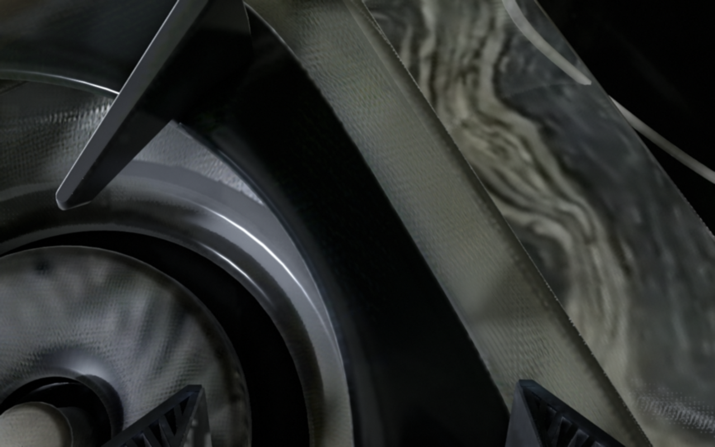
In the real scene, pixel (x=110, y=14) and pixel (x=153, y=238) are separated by 0.08 meters, point to point.
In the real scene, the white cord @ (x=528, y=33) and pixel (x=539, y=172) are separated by 0.08 meters, point to point.
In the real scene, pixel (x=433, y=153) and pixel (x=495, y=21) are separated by 0.23 meters, point to point.
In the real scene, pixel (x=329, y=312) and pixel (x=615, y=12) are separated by 0.42 meters, point to point.
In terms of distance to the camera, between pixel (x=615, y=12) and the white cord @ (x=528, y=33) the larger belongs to pixel (x=615, y=12).
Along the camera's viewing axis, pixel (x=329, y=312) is 0.12 meters out.
